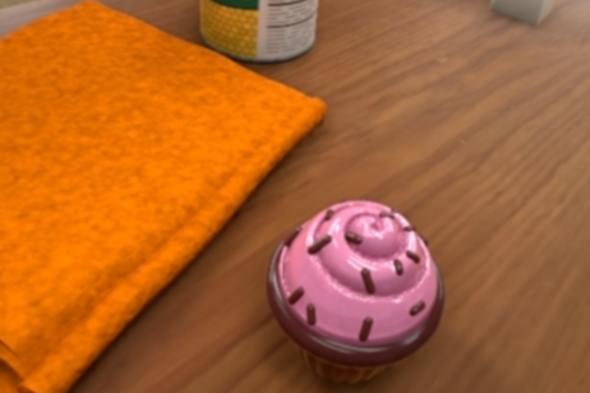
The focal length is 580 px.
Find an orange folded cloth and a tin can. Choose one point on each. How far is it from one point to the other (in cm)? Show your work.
Orange folded cloth: pixel (49, 111), depth ≈ 23.4 cm
Tin can: pixel (245, 40), depth ≈ 29.7 cm
Offset across the image ≈ 7.6 cm
Depth offset = 29.7 - 23.4 = 6.3 cm
Total distance = √(offset across the image² + depth offset²) = √(7.6² + 6.3²) = 9.9 cm
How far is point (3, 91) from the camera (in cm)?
24.2
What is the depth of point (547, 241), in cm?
23.1
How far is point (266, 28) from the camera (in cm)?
29.4
